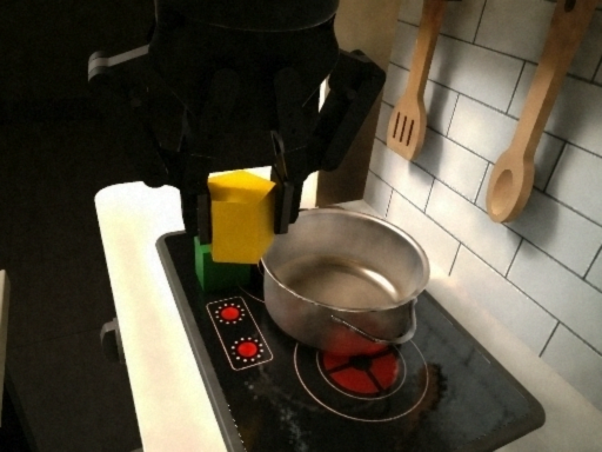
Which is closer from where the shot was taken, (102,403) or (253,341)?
(253,341)

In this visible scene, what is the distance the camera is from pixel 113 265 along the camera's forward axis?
0.375 metres

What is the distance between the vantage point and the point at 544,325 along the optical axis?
0.323 metres

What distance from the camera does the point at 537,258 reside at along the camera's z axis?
1.049 ft

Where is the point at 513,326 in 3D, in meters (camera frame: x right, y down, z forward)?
(0.163, 0.077, 0.349)

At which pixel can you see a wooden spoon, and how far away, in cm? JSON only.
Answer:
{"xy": [567, 24], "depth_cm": 25.1}

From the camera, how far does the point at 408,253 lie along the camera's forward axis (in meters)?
0.349

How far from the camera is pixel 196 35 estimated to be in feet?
0.593

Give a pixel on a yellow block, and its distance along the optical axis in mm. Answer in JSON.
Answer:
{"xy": [239, 210], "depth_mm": 237}

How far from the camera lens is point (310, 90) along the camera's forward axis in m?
0.213

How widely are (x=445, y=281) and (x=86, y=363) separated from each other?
84.2 cm

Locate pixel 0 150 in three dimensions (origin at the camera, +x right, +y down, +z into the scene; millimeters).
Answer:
(-1159, -293, 1751)

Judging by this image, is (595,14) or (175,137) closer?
(595,14)

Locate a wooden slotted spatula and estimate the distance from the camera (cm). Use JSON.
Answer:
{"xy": [412, 128], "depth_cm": 38.6}

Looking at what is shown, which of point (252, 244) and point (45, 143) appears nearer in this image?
point (252, 244)

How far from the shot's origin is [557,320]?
0.313 m

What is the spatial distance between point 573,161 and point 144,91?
25.6cm

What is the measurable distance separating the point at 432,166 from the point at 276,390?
9.25 inches

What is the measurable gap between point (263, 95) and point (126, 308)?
20.8 cm

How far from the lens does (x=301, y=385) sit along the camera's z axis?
28.8cm

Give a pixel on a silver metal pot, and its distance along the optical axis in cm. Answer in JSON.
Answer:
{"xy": [361, 285], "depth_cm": 37.6}
